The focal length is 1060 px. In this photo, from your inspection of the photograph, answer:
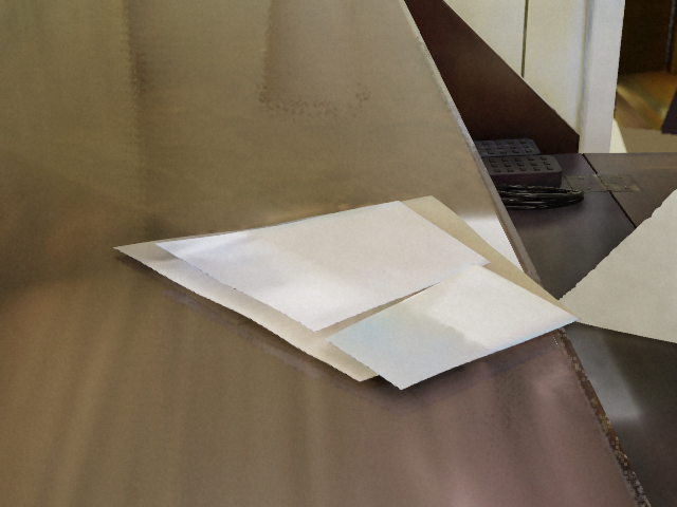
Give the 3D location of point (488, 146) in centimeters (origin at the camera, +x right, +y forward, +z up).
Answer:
(15.4, 108.8, 11.1)

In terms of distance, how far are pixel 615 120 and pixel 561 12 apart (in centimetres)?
18.7

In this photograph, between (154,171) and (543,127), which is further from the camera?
(543,127)

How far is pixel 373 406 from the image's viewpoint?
0.934 feet

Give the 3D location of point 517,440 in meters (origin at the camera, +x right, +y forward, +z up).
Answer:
(0.046, 0.270, -0.048)

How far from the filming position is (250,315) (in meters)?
0.32

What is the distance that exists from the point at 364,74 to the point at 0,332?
0.28 meters

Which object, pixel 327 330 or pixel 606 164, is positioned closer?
pixel 327 330

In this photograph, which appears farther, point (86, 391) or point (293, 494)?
point (86, 391)

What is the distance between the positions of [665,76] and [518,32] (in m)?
0.23

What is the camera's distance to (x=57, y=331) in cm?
32.3

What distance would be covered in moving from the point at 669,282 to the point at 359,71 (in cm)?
42.0

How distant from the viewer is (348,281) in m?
0.33

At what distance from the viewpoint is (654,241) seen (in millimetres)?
926

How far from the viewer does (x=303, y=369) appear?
302 mm

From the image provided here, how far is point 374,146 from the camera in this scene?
45.5cm

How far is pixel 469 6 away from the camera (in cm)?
150.5

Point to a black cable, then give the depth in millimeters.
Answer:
(546, 202), 989 millimeters

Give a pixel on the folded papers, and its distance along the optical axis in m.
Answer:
(431, 288), 0.325 m
